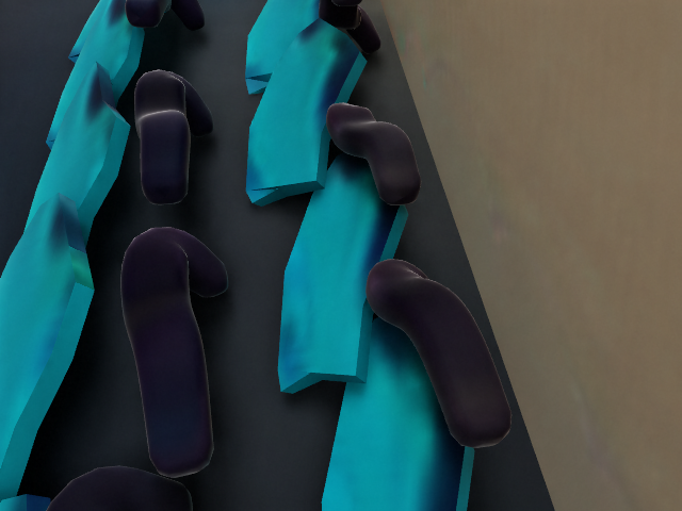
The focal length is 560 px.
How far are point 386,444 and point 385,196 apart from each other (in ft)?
0.197

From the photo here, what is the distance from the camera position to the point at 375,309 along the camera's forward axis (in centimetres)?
13.0

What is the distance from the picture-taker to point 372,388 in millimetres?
131

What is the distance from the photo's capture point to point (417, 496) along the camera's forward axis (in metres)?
0.112

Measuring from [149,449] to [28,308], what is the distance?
0.055 metres

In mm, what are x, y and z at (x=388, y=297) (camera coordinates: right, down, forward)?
(11, 9, 124)

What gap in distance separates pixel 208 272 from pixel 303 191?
47 mm

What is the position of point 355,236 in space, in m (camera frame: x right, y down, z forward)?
(0.004, -0.005, 0.154)

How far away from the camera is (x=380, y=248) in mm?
146

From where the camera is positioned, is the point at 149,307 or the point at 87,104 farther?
the point at 87,104

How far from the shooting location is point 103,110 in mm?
168

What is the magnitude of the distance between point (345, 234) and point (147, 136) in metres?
0.059

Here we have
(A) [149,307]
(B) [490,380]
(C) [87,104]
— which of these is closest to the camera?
(B) [490,380]

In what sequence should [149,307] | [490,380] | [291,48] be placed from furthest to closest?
[291,48], [149,307], [490,380]

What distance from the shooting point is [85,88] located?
0.182m

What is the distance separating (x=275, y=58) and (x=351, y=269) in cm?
11.5

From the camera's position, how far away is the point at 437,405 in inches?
4.70

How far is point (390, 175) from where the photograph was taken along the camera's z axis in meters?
0.140

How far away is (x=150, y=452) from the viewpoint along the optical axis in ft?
0.329

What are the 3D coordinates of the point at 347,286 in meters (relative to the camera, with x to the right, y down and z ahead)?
(0.002, 0.008, 0.145)

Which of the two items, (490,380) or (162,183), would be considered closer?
(490,380)

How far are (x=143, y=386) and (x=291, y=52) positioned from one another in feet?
0.477

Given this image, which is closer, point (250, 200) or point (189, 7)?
point (250, 200)
